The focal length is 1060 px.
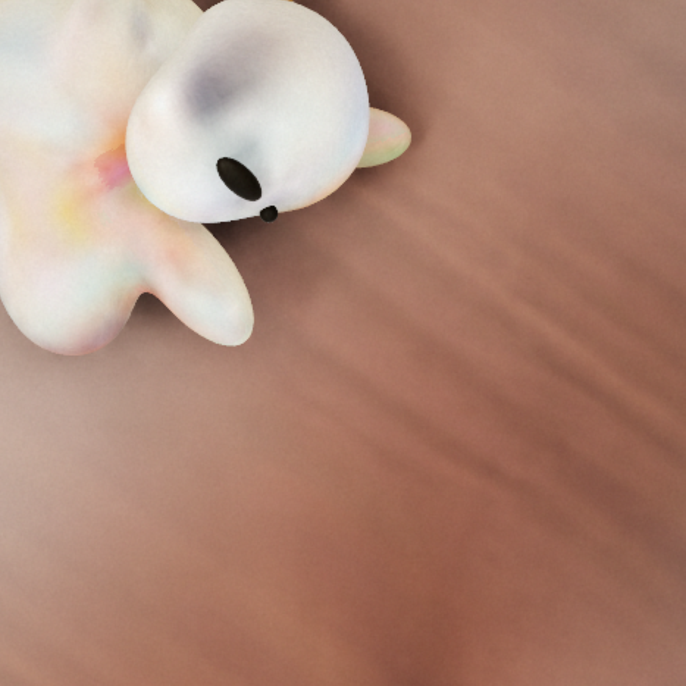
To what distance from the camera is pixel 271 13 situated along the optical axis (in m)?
0.14

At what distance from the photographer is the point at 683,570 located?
0.17m

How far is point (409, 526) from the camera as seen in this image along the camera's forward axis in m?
0.18

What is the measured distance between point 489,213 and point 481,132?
1.3 centimetres

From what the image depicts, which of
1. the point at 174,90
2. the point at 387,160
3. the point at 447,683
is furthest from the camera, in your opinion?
the point at 447,683

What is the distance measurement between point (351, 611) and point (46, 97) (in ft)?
0.32

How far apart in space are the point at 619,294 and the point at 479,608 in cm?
5.8

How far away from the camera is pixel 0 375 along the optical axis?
17.5cm

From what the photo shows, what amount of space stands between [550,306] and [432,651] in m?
0.06

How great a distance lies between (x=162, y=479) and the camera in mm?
177

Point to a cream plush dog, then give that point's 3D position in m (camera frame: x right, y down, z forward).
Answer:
[160, 113], at (-0.023, -0.029, 0.132)

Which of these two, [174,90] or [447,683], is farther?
[447,683]

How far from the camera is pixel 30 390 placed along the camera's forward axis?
0.17 meters

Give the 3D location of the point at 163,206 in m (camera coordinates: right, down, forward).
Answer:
(-0.023, -0.018, 0.140)

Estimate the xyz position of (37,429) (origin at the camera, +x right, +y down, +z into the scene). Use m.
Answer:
(-0.050, 0.014, 0.176)

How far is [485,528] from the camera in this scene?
17.5 centimetres

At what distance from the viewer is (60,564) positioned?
0.18m
